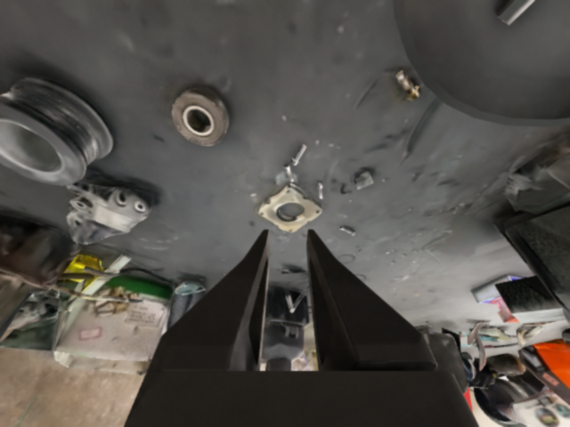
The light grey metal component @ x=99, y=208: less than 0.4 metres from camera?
yep
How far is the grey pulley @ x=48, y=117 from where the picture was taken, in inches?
5.0 inches
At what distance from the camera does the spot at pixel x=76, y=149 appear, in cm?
13.4 centimetres
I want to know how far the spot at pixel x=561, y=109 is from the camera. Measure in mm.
79 millimetres
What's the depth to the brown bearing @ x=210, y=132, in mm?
150 millimetres
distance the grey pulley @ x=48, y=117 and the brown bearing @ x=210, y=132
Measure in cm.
8.9 centimetres
